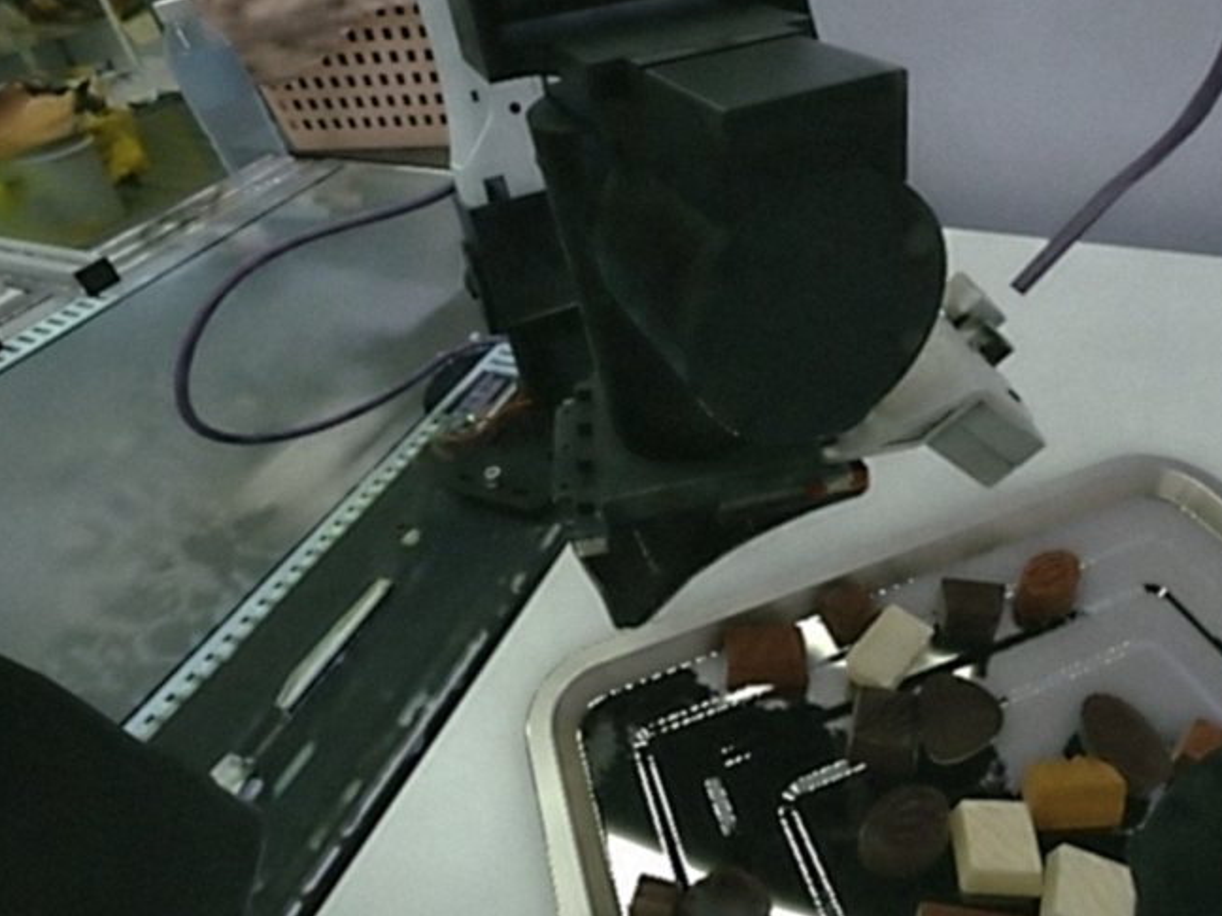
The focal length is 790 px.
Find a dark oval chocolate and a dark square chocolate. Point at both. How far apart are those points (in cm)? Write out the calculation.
Dark oval chocolate: at (1141, 745), depth ≈ 29.1 cm
Dark square chocolate: at (875, 737), depth ≈ 30.2 cm
Offset across the image ≈ 9.5 cm
Depth offset = 30.2 - 29.1 = 1.1 cm
Distance = sqrt(offset across the image^2 + depth offset^2) = sqrt(9.5^2 + 1.1^2) = 9.6 cm
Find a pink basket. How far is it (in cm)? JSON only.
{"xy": [348, 135], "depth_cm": 85.3}
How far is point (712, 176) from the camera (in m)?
0.132
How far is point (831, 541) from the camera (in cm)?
40.1
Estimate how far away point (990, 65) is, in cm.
58.1
